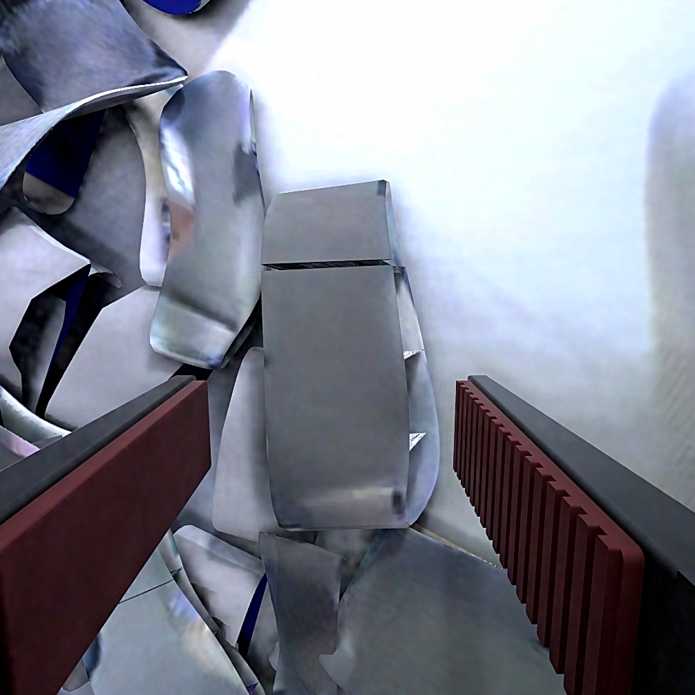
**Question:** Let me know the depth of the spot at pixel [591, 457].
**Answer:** around 66 mm

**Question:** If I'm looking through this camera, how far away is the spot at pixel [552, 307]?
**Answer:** around 133 mm

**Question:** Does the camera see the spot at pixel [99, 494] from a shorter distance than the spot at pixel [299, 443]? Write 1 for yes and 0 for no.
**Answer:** 1

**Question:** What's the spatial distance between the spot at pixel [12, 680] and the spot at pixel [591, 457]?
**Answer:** around 70 mm

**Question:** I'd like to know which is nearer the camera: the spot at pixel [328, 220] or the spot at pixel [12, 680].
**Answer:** the spot at pixel [12, 680]

